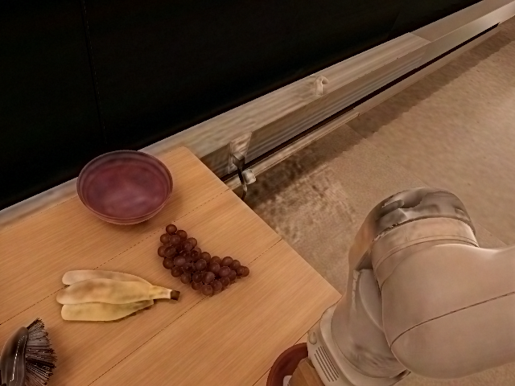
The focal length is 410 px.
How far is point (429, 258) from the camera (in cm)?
25.6
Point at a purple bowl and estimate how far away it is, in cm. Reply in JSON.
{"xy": [132, 178], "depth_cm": 75.1}
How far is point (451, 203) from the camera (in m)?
0.28
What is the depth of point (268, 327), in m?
0.64
